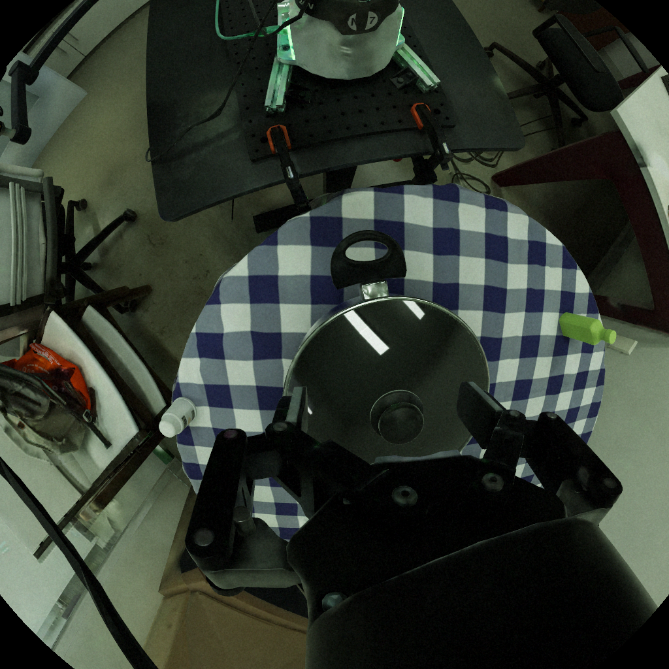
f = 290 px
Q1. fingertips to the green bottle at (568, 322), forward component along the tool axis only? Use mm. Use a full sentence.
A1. To be level with the green bottle at (568, 322), the gripper must still advance 224 millimetres.

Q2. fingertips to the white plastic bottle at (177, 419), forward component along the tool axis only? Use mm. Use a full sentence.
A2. To be level with the white plastic bottle at (177, 419), the gripper must still advance 179 millimetres.

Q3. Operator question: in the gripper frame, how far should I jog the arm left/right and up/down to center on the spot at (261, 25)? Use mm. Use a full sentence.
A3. To line the gripper up with the spot at (261, 25) in its own frame, it should move 101 millimetres to the left and 334 millimetres up.

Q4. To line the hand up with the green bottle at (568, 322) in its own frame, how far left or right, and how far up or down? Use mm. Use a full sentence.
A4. To line the gripper up with the green bottle at (568, 322) in its own frame, it should move 380 millimetres to the right and 12 millimetres down.

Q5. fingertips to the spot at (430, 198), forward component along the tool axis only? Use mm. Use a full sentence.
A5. To be level with the spot at (430, 198), the gripper must still advance 255 millimetres.

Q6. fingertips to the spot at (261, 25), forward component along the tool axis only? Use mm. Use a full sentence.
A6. To be level with the spot at (261, 25), the gripper must still advance 104 millimetres.

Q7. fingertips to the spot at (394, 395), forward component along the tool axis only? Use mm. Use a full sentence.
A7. To be level with the spot at (394, 395), the gripper must still advance 108 millimetres.

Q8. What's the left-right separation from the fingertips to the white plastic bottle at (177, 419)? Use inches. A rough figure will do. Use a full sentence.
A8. Taken left-right from the claw, the white plastic bottle at (177, 419) is located 10 inches to the left.

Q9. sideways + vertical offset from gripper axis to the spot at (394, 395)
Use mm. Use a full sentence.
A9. To line the gripper up with the spot at (394, 395) in its own frame, it should move 35 millimetres to the right and 63 millimetres down.

